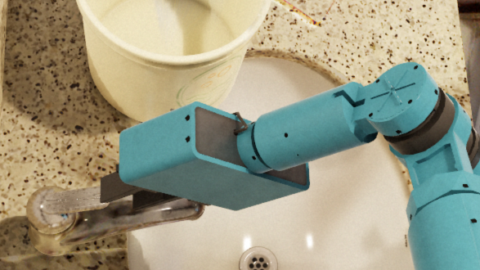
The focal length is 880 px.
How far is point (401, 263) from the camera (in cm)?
106.8
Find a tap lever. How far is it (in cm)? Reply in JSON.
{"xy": [47, 213], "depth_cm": 83.8}
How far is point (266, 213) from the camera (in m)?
1.160
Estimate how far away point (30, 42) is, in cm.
99.6
